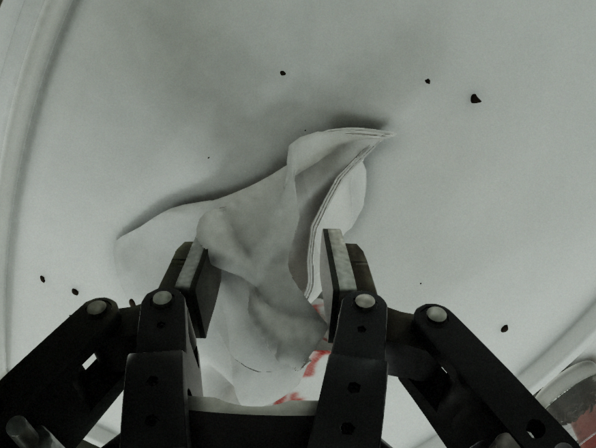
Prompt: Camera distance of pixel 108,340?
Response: About 8.1 cm

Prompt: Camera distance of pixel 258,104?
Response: About 15.7 cm

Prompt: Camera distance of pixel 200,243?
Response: About 11.6 cm

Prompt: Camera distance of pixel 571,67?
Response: About 14.4 cm

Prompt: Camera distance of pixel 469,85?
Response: About 15.3 cm

